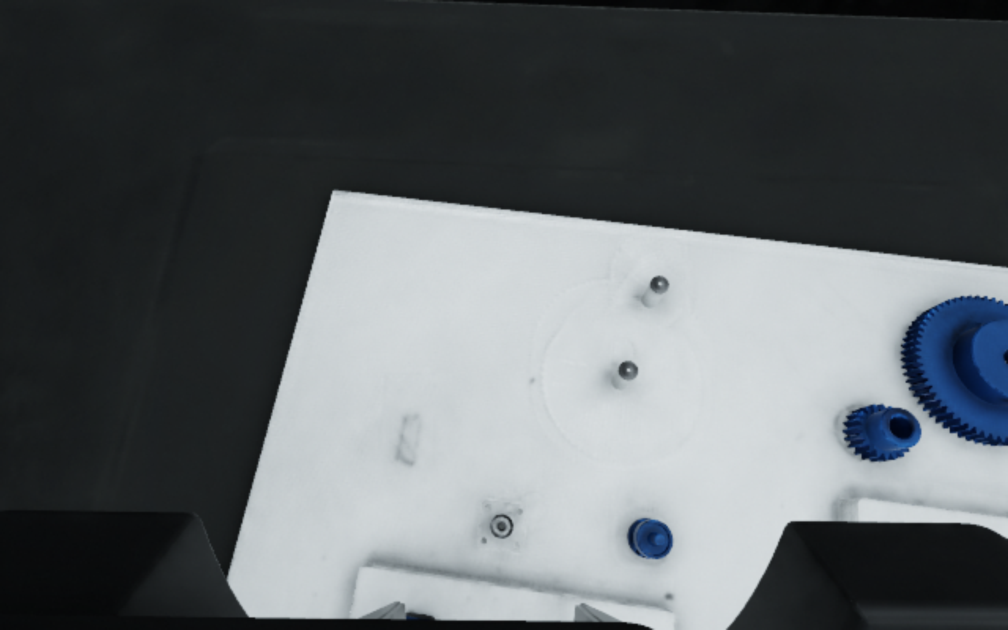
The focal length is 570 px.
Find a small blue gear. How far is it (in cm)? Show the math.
Position in the image: (876, 441)
Endpoints: (882, 403), (882, 461)
Apparent size = 461 − 403 = 58 px
Physical size ≈ 2.3 cm
Distance = focal length × physical size / apparent size = 570 × 2.3 / 58 = 22.6 cm
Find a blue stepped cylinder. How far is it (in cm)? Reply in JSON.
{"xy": [659, 534], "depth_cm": 20.1}
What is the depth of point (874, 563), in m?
0.05
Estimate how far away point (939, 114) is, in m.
0.30
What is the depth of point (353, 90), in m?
0.30
